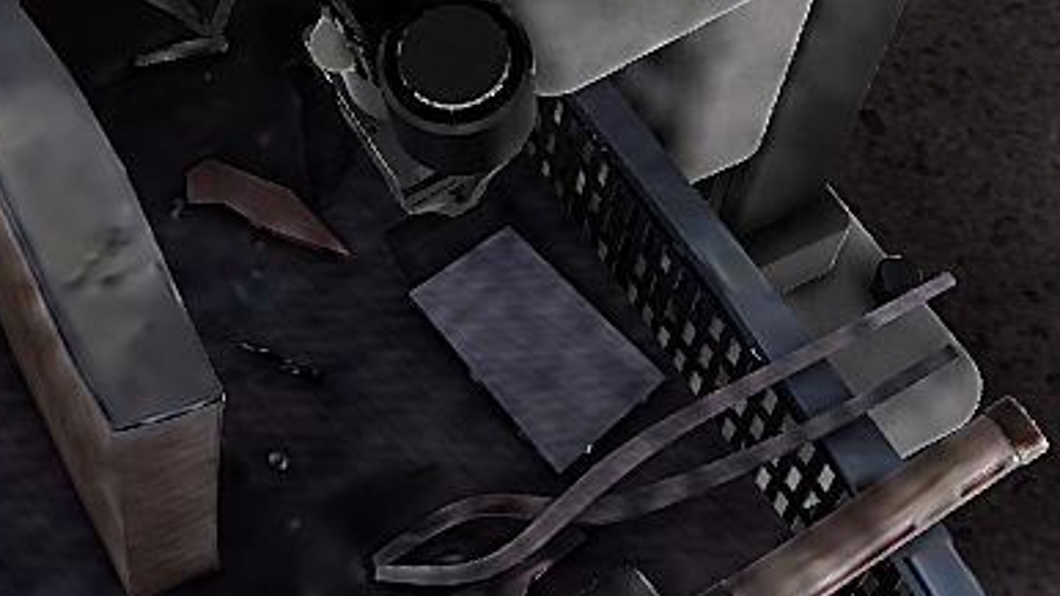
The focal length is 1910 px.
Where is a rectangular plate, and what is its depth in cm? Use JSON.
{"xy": [517, 317], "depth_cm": 134.1}
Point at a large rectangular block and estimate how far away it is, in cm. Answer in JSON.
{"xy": [23, 223], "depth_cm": 109.5}
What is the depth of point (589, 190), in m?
1.379
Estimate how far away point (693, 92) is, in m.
1.325
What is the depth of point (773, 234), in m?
1.625
